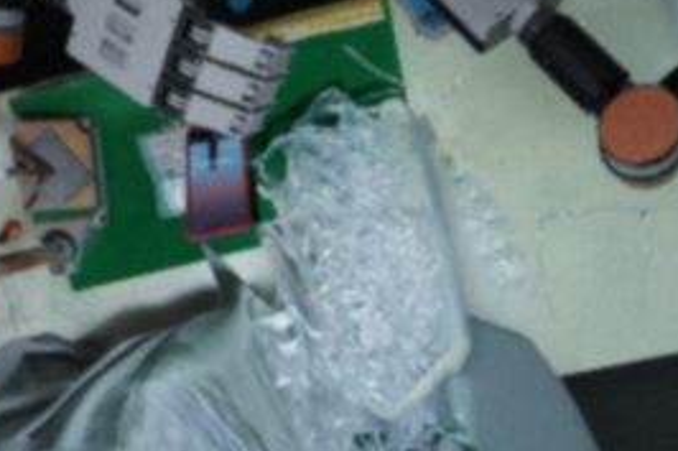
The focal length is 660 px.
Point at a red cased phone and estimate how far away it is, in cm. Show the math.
Location: (228, 194)
Edges: (186, 184), (249, 184)
Apparent size = 249 - 186 = 63 px
Real size: about 8.0 cm
Depth = focal length * real size / apparent size = 660 * 8.0 / 63 = 83.8 cm
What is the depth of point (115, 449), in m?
0.784
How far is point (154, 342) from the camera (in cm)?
81.3
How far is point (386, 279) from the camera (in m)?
0.861
